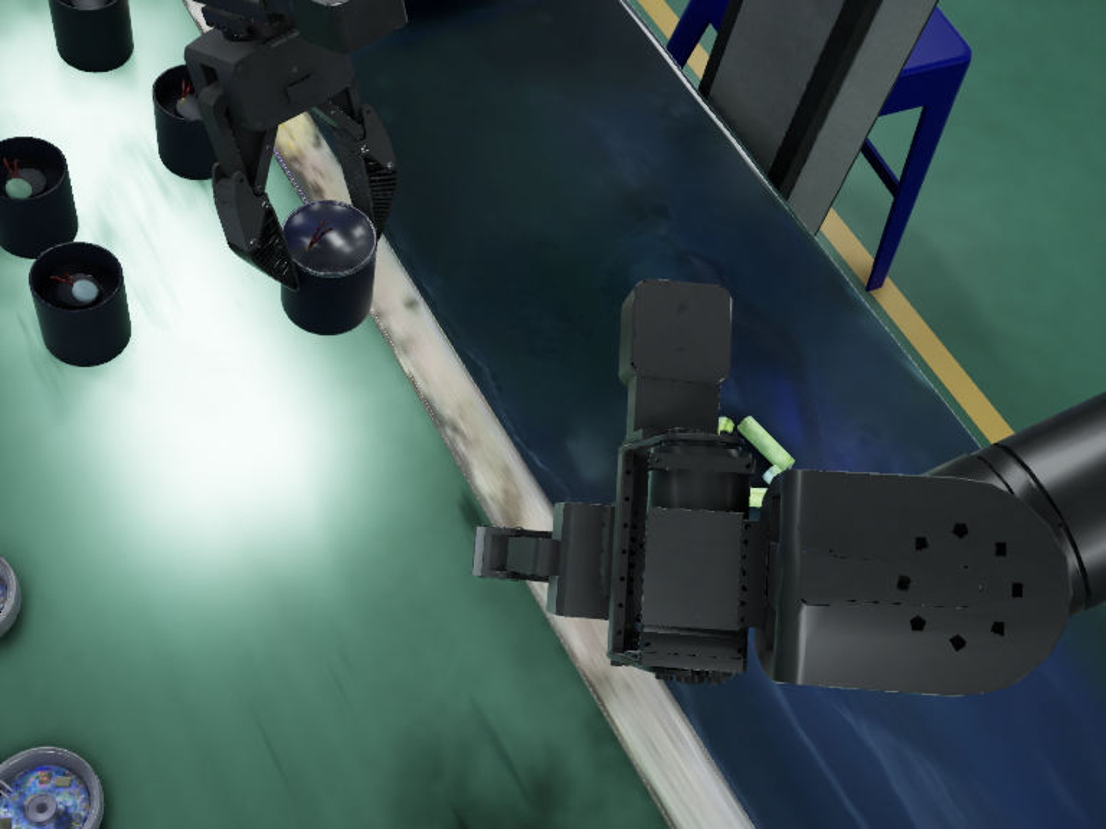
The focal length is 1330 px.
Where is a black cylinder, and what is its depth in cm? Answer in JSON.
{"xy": [336, 301], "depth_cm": 88.0}
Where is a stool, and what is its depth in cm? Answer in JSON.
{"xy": [936, 49], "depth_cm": 177.6}
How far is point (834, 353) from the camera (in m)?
1.09
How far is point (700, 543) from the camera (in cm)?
52.0
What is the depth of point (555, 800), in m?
0.86
